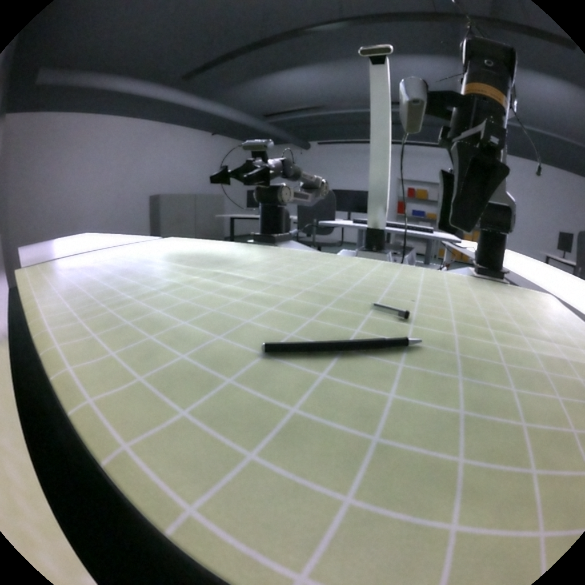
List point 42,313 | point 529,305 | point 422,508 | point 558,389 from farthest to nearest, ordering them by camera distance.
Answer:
point 529,305 > point 42,313 > point 558,389 > point 422,508

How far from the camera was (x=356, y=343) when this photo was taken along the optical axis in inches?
7.58

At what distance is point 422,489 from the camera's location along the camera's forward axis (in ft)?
0.259

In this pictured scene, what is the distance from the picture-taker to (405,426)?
0.387 ft

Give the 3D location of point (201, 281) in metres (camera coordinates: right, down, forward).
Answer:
(-0.133, -0.016, 0.363)

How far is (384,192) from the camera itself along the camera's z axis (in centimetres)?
61.3

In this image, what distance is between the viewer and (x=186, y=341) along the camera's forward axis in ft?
0.649

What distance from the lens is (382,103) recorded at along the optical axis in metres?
0.538

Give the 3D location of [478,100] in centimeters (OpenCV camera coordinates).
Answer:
(18.2, -18.8, 15.8)

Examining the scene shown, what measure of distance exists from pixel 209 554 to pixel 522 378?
23.2 cm

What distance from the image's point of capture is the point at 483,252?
0.471 metres

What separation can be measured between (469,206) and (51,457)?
1.414m

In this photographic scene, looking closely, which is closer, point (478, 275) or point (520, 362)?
point (520, 362)

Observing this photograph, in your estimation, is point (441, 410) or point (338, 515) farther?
point (441, 410)

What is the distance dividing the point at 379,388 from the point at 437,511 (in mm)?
89

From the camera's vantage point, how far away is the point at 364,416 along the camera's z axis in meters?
0.128

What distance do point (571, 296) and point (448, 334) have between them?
0.583 meters

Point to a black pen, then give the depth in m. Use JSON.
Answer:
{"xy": [333, 346], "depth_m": 0.191}
